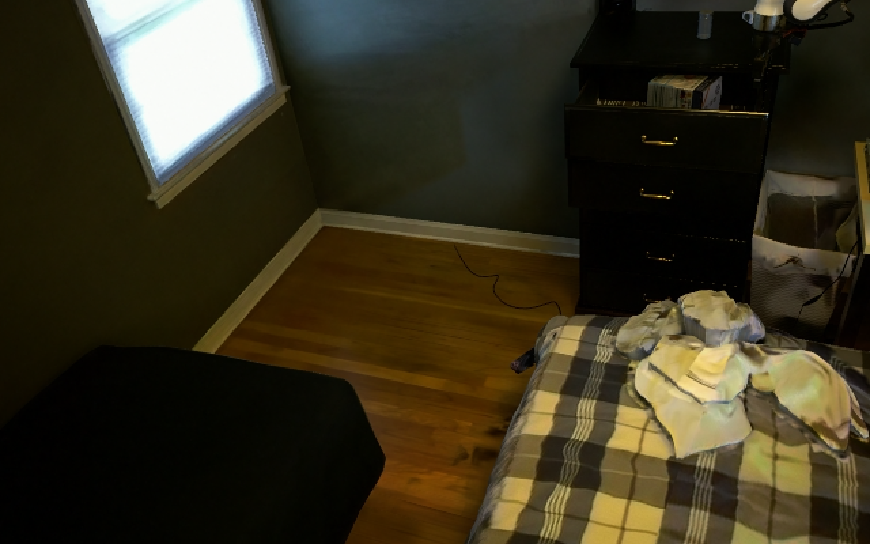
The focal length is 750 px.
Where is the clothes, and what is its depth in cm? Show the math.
Position in the image: (699, 376)
Edge pixels: (634, 377), (833, 367)
Size in the image = sqrt((833 - 634)^2 + (377 - 367)^2) = 199 px
Physical size ≈ 51.1 cm
Depth = focal length * physical size / size in the image = 750 * 51.1 / 199 = 192.6 cm
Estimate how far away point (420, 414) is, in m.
2.921
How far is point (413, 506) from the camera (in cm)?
258.6
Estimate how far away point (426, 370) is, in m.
3.109
